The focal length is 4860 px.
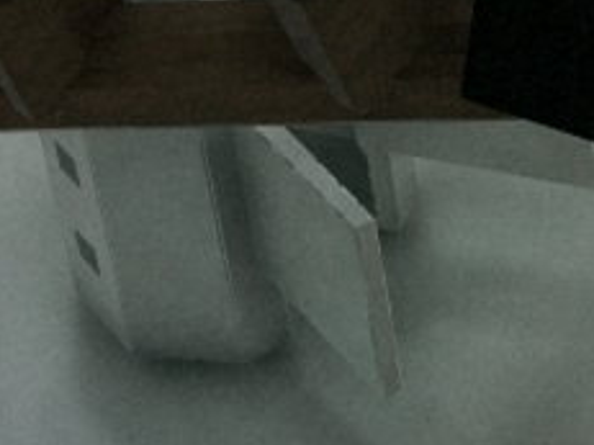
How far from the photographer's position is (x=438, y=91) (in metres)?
0.447

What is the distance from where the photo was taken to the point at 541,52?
42.5 cm

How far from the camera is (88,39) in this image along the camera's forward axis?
1.536 ft

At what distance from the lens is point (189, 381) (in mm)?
584

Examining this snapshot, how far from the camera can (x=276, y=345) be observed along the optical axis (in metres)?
0.585

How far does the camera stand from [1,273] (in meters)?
0.601

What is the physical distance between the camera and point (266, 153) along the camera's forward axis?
0.552 meters

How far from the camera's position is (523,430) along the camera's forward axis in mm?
572

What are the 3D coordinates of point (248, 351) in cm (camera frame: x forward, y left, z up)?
(58.3, 0.6, -1.5)

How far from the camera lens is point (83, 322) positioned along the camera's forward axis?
0.593 metres
